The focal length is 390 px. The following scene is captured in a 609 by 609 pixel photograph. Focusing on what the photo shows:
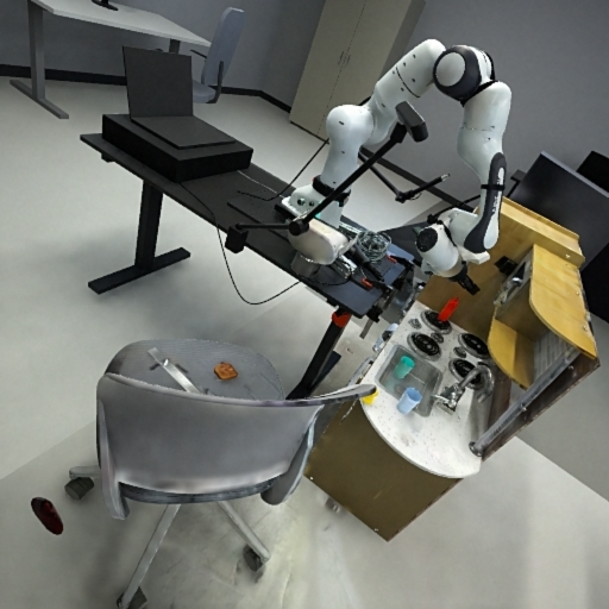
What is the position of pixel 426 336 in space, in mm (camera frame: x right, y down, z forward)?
(443, 114, 1428)

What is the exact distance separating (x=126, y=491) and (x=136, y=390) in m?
0.386

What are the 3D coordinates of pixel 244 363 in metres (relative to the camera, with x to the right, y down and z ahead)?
(-0.180, 0.177, 1.179)

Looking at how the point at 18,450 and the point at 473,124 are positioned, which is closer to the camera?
the point at 473,124

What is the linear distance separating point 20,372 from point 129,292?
0.601 meters

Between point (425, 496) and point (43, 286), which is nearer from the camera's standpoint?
point (425, 496)

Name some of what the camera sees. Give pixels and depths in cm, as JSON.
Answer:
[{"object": "faucet", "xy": [491, 378], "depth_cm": 105.7}, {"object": "chair", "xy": [227, 421], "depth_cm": 72.5}, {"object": "flat black box", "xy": [149, 154], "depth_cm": 138.4}, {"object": "laptop", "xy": [157, 79], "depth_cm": 148.4}]

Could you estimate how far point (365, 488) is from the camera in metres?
1.344

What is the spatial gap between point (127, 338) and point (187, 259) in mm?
700

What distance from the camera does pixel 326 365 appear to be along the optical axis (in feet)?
6.188

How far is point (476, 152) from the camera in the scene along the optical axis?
100.2 cm

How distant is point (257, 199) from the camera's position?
149.4cm

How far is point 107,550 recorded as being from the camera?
1.099 meters

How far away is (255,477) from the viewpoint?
0.894m

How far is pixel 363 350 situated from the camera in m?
2.185

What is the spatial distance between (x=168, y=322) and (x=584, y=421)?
2.511 meters

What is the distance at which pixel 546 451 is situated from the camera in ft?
6.822

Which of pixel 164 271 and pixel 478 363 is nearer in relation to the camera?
pixel 478 363
